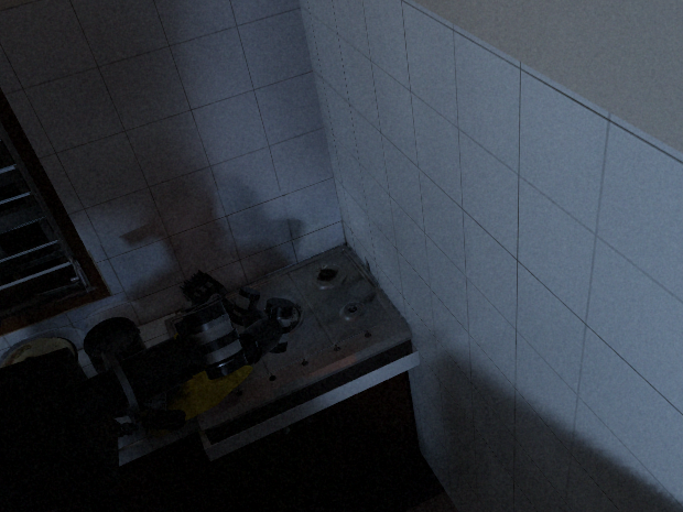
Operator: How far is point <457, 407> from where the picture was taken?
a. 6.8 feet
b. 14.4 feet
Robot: a. 6.8 feet
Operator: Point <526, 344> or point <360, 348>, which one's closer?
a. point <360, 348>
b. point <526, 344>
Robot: b. point <526, 344>
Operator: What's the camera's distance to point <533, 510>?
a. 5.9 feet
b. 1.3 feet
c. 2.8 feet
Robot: a. 5.9 feet
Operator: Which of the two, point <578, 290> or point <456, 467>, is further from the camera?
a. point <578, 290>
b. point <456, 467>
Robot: b. point <456, 467>
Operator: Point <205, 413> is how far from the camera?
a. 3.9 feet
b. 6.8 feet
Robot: b. 6.8 feet
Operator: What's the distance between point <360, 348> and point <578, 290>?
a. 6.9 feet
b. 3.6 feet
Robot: b. 3.6 feet
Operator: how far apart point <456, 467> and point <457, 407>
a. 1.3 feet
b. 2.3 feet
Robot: a. 1.3 feet
